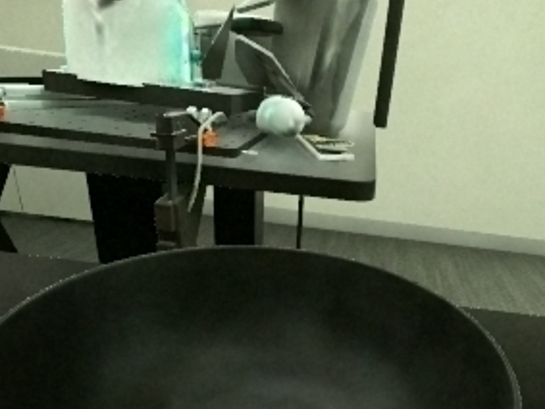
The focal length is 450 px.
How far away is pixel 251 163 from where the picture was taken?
48.3 centimetres

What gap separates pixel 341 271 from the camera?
0.730 ft

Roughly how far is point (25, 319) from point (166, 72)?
19.40 inches

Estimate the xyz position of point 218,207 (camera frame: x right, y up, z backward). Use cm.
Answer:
(-10.4, -2.3, -104.5)

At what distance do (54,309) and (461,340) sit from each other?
0.16 metres

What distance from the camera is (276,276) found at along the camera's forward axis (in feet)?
0.76

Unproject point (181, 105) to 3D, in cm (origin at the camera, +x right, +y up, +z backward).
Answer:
(-9.7, 10.5, -60.0)

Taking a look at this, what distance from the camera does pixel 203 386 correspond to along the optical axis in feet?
0.68

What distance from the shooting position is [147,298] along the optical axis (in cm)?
21.2

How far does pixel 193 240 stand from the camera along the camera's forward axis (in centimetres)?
48.8

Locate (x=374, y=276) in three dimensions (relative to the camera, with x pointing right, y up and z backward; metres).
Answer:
(0.052, -0.037, -0.213)

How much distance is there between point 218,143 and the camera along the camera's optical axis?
519 mm

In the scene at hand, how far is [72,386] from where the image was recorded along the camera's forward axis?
0.570ft

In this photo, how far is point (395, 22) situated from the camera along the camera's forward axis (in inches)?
33.70
